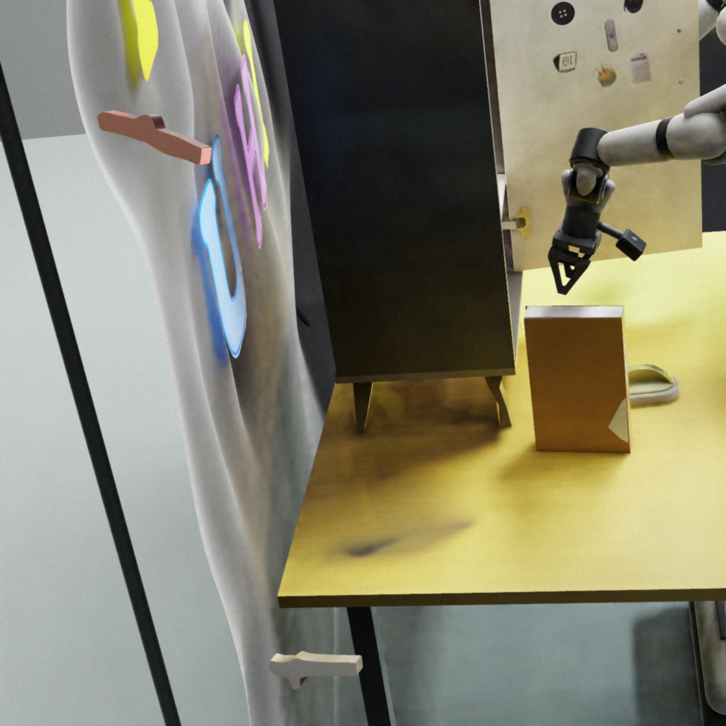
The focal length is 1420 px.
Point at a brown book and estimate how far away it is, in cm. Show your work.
Position in the image: (562, 392)
Endpoints: (529, 382), (628, 376)
Apparent span = √((628 − 529)² + (382 − 376)²) = 99 px
True span ≈ 16.5 cm
Distance = focal length × true span ÷ apparent span = 1420 × 16.5 ÷ 99 = 236.7 cm
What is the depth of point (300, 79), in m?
2.251
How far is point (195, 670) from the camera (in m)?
3.236
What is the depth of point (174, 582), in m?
3.528
